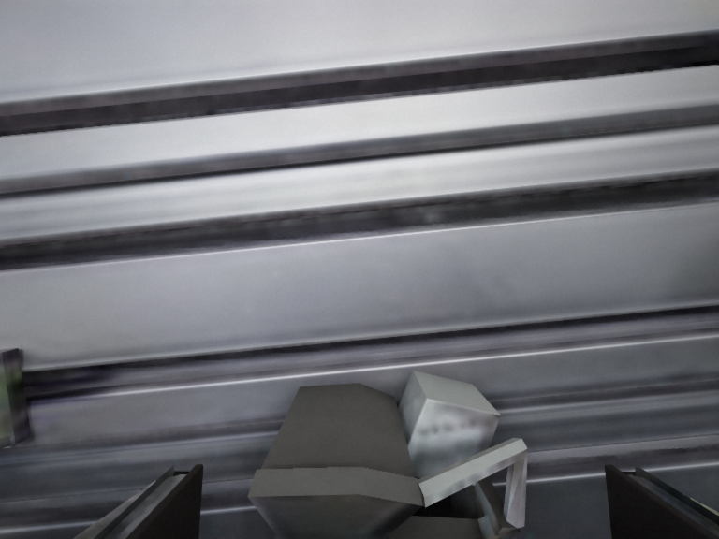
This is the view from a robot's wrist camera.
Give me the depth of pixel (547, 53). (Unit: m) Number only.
0.068
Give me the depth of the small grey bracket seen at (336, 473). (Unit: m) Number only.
0.039
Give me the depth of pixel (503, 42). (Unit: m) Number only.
0.067
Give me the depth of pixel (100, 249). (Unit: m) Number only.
0.081
